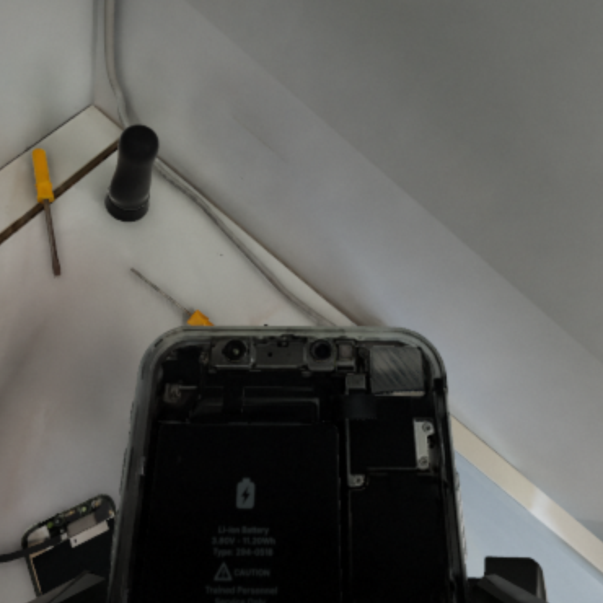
What's the distance from my viewpoint to the yellow flat-head screwdriver near <39, 170>?
(1) 0.52 m (2) 0.24 m (3) 0.05 m (4) 0.11 m
(1) 0.52 m
If you measured straight from the yellow flat-head screwdriver near <39, 170> to the surface at <434, 553> with a ruler, what would you get?
(1) 1.08 m (2) 0.76 m (3) 0.53 m
(3) 0.53 m
The surface at <434, 553> is how far from the camera?
(1) 0.07 m (2) 0.12 m (3) 0.02 m (4) 0.04 m
(2) 0.12 m
Tell me by how much the black rounded cylinder near <131, 189> is farther from the camera than the surface at <395, 504>.
(1) 0.25 m (2) 0.54 m (3) 0.37 m
(3) 0.37 m
i need the depth for the surface at <321, 519>
(1) 0.07 m (2) 0.12 m
(2) 0.12 m
how far is the black rounded cylinder near <131, 189> from the surface at <418, 401> in real life
(1) 0.23 m (2) 0.42 m (3) 0.12 m
(2) 0.42 m
i need the depth for the surface at <418, 401>
(1) 0.03 m (2) 0.13 m (3) 0.06 m
(2) 0.13 m
